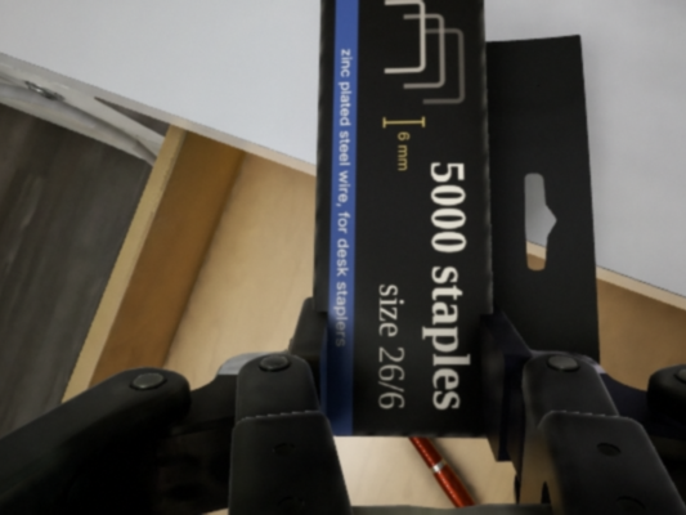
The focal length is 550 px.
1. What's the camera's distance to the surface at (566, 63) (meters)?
0.155 meters
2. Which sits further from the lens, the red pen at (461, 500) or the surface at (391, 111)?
the red pen at (461, 500)
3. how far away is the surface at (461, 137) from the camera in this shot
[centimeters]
12.5 centimeters
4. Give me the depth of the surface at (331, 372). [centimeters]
11.9 centimeters
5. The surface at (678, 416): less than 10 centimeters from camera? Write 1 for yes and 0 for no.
1
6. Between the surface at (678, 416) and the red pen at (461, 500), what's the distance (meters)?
0.299 meters
